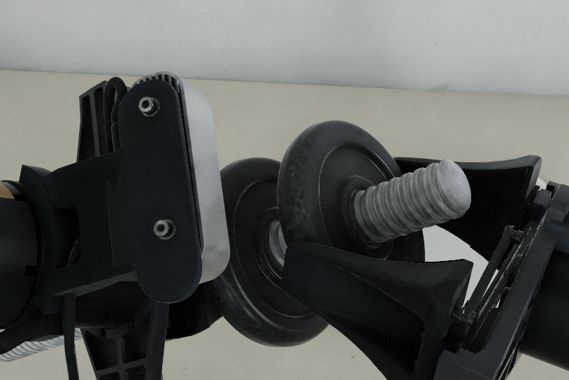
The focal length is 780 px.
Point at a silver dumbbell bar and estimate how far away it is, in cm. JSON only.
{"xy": [403, 204], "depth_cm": 31.6}
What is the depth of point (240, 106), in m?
0.868
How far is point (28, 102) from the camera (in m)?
0.858
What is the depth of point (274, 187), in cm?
37.8
